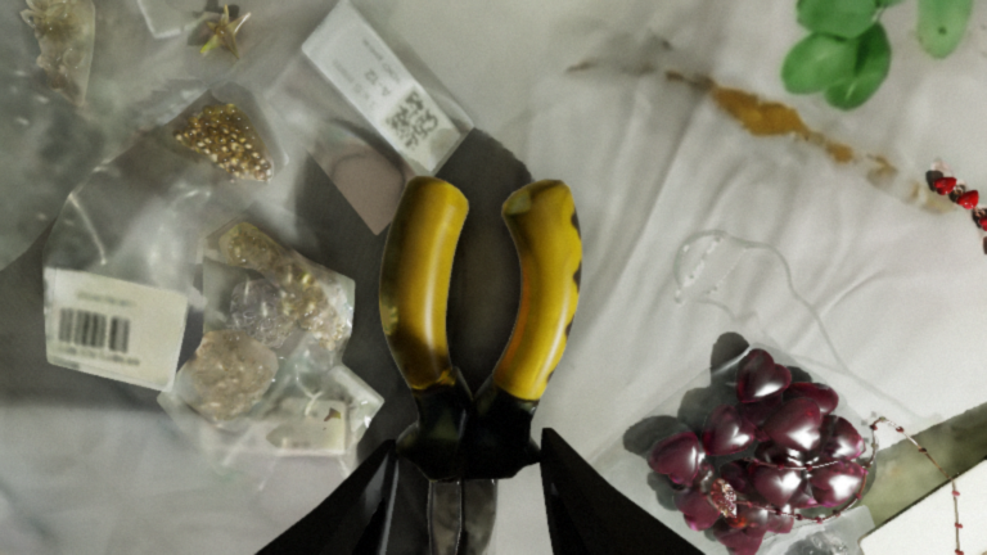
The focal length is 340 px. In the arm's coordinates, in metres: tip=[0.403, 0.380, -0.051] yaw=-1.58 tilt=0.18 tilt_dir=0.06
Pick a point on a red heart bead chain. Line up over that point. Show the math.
Red heart bead chain: at (943, 183)
Spot straight below the gripper: (470, 435)
Error right in the picture ≈ 0.152 m
Error up in the picture ≈ 0.085 m
Picture right, in the arm's axes = (cos(yaw), sin(yaw)) = (cos(-1.58), sin(-1.58)) = (-0.009, -1.000)
Picture up, in the arm's axes = (-sin(yaw), cos(yaw)) = (1.000, -0.009)
Move = error right * picture right + error up * picture up = 0.152 * (-0.009, -1.000) + 0.085 * (1.000, -0.009) = (0.084, -0.153) m
Goal = tip + move = (0.403, 0.380) + (0.084, -0.153) = (0.487, 0.227) m
Length of the move = sqrt(0.084^2 + (-0.153)^2) = 0.175 m
Lined up before moving (within 0.02 m)? 0.175 >= 0.02, so no
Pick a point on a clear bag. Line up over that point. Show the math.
Clear bag: at (378, 93)
Spot straight below the gripper: (470, 435)
Error right in the picture ≈ -0.027 m
Error up in the picture ≈ 0.107 m
Picture right, in the arm's axes = (cos(yaw), sin(yaw)) = (cos(-1.58), sin(-1.58)) = (-0.009, -1.000)
Picture up, in the arm's axes = (-sin(yaw), cos(yaw)) = (1.000, -0.009)
Move = error right * picture right + error up * picture up = -0.027 * (-0.009, -1.000) + 0.107 * (1.000, -0.009) = (0.107, 0.026) m
Goal = tip + move = (0.403, 0.380) + (0.107, 0.026) = (0.510, 0.406) m
Length of the move = sqrt(0.107^2 + 0.026^2) = 0.110 m
Lined up before moving (within 0.02 m)? 0.110 >= 0.02, so no
